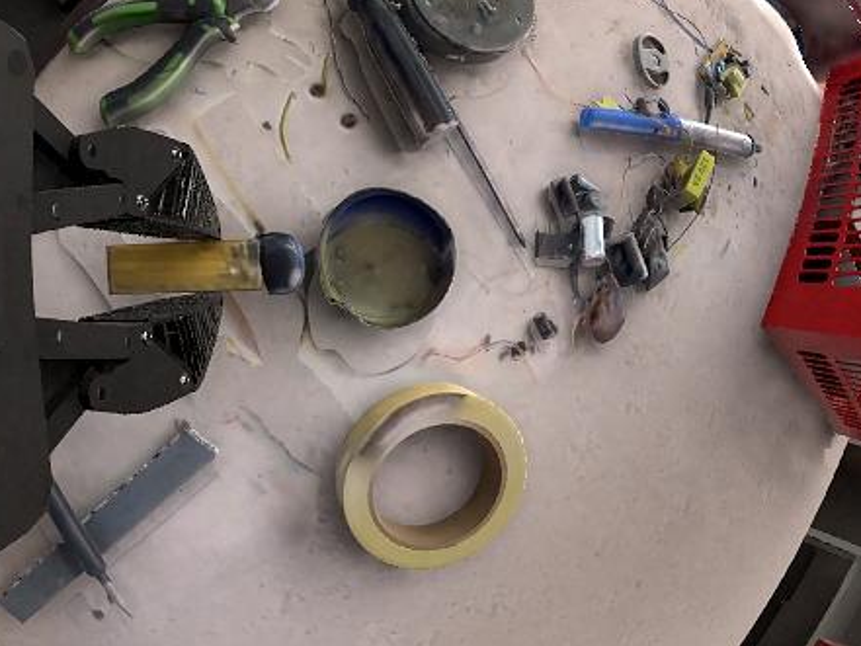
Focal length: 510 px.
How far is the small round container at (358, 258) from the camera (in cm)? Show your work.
Actual size ≈ 6.5 cm
Edges: (326, 221), (447, 294)
Apparent size = √((447 − 326)² + (294 − 221)²) = 141 px
Depth = focal length × actual size ÷ apparent size = 510 × 6.5 ÷ 141 = 23.5 cm
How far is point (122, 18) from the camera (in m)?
0.190
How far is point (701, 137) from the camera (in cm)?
29.1
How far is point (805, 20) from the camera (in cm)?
42.2
